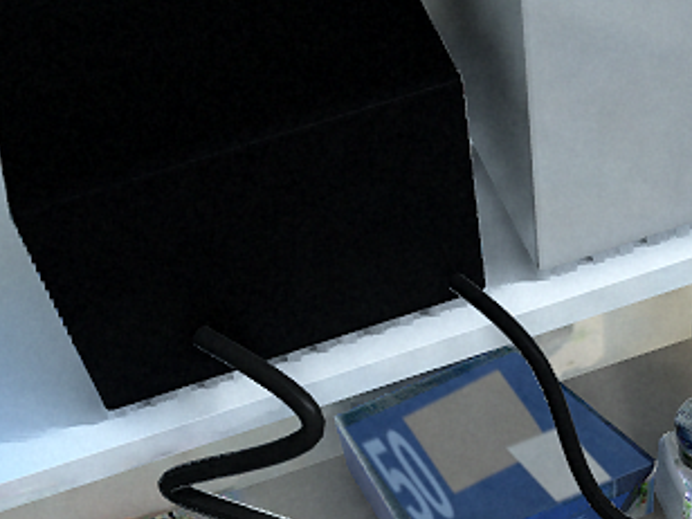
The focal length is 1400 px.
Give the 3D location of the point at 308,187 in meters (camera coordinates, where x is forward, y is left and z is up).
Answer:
(0.466, 0.012, 0.024)

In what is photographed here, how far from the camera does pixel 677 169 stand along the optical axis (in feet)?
1.682

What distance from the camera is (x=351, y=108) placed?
0.449 meters

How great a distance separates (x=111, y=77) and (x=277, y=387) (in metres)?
0.118

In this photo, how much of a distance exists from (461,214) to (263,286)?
2.92 inches

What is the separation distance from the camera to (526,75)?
0.458m

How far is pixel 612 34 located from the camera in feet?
1.491

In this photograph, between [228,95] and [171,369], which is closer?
[228,95]

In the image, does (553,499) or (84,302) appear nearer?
(84,302)

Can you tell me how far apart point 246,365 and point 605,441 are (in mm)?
341

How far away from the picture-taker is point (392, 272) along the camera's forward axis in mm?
509

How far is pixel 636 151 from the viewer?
0.499 meters

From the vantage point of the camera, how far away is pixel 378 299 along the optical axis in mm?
518

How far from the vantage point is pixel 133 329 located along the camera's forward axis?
492 mm

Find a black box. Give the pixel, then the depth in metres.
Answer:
(302,149), 0.453 metres

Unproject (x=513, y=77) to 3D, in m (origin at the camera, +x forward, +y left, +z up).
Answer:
(0.474, -0.057, 0.062)

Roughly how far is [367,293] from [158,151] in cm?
10.4
